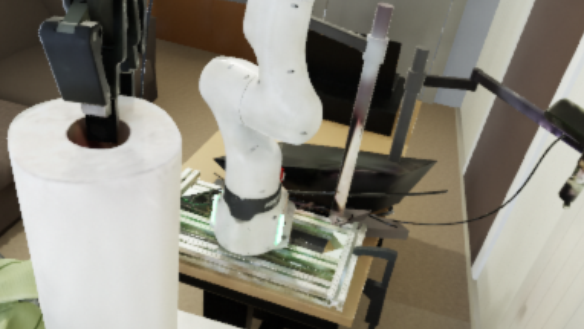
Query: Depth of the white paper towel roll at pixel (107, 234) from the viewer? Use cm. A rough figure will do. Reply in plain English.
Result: I'd estimate 33 centimetres.
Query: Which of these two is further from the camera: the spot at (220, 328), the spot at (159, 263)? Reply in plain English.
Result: The spot at (220, 328), by depth.
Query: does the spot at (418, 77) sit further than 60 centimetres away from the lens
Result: yes
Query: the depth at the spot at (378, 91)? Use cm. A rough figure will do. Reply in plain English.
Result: 167 centimetres, roughly.
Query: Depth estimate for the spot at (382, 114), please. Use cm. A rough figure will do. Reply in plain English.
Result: I'd estimate 160 centimetres.
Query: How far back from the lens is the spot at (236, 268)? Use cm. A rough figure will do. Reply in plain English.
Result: Looks like 103 centimetres.
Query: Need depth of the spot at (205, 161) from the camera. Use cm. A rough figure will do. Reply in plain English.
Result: The camera is 140 centimetres from the spot at (205, 161).
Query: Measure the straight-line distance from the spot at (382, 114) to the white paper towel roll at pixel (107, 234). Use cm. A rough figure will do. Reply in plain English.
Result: About 137 centimetres apart.
